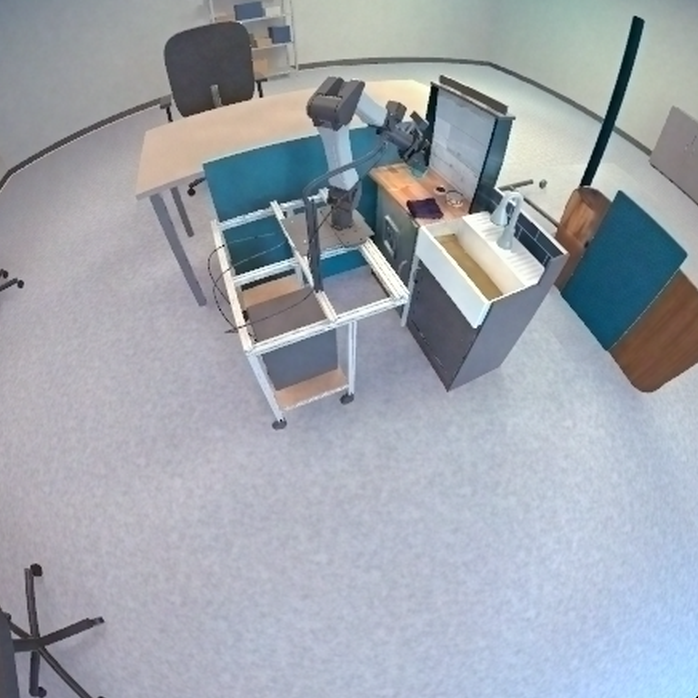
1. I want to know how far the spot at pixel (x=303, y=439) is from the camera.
About 1.207 m
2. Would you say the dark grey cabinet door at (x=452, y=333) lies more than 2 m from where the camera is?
No
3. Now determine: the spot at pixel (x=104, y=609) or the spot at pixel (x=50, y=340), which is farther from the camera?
The spot at pixel (x=50, y=340)
